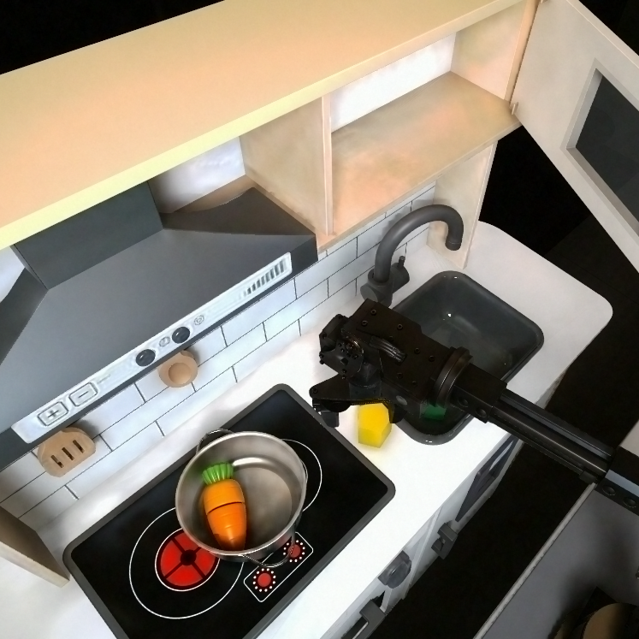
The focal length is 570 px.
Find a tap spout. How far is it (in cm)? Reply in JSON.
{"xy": [387, 252], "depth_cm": 68.2}
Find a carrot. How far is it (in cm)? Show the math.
Location: (221, 523)
Endpoints: (210, 526), (246, 526)
Span in pixels = 246 - 210 = 36 px
True span ≈ 3.3 cm
Distance = focal length · true span / span in pixels = 570 · 3.3 / 36 = 52.2 cm
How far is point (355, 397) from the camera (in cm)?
51.5
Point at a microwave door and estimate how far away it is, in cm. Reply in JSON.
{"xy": [634, 147], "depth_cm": 43.9}
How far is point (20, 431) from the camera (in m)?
0.328
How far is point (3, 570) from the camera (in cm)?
53.3
